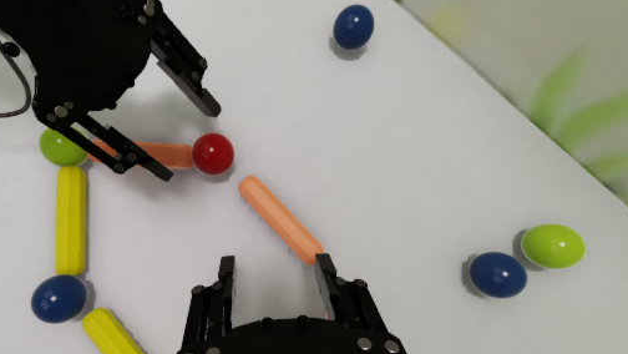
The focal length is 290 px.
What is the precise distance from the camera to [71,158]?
7.47 inches

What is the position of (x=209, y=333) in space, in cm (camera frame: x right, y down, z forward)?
(-4.5, 6.8, 11.2)

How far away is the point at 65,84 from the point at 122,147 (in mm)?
41

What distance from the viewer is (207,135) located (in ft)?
0.681

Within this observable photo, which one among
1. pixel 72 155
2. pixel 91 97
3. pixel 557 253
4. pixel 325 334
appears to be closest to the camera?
pixel 325 334

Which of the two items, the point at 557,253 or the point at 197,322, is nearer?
the point at 197,322

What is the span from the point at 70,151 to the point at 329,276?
0.204 meters

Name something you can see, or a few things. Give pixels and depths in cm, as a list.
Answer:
- orange stick (259, 193): 21.5 cm
- green ball (540, 242): 24.1 cm
- red ball (204, 150): 20.1 cm
- yellow stick (74, 196): 18.9 cm
- blue ball (487, 278): 22.4 cm

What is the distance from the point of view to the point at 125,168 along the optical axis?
158mm

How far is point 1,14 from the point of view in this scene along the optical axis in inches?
4.25

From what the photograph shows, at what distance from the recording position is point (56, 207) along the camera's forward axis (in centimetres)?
18.3

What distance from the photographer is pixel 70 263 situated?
0.575 ft

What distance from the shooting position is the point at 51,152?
0.595ft

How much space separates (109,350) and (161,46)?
0.661 feet

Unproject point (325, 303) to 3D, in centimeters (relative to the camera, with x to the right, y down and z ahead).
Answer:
(0.5, 6.8, 15.3)

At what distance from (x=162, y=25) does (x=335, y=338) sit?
0.611 feet

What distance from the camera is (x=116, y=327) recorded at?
17.5 centimetres

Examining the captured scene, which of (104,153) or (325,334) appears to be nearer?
(325,334)
